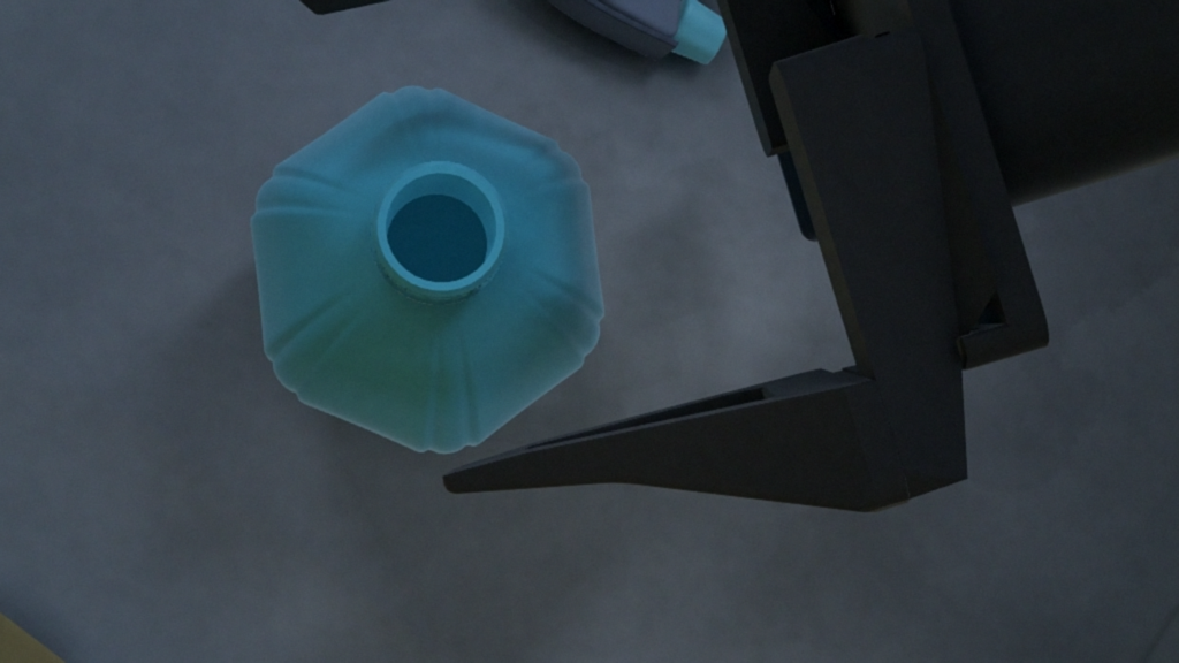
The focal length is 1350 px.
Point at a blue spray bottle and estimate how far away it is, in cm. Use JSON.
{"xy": [415, 340], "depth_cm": 26.5}
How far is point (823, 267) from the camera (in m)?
0.404
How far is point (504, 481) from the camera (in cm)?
23.3
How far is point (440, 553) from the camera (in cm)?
38.3
